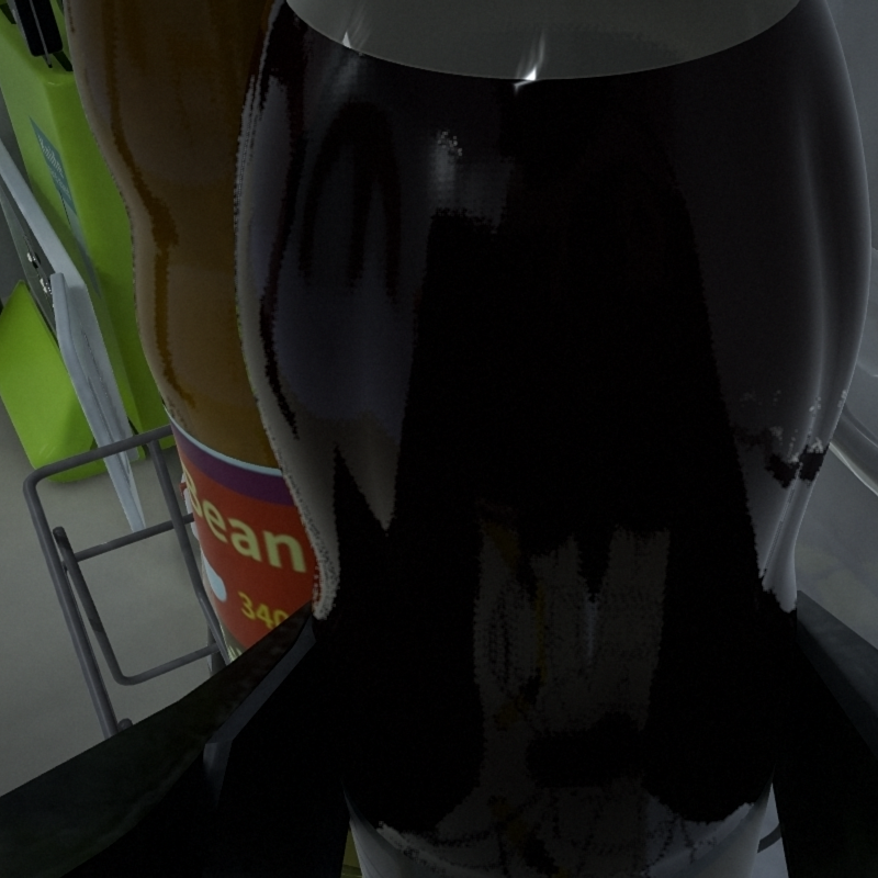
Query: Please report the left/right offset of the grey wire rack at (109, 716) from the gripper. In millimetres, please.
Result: left: 67 millimetres
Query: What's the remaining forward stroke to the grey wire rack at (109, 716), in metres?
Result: approx. 0.007 metres
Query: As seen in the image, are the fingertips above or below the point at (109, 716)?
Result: above
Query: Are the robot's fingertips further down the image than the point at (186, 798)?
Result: no
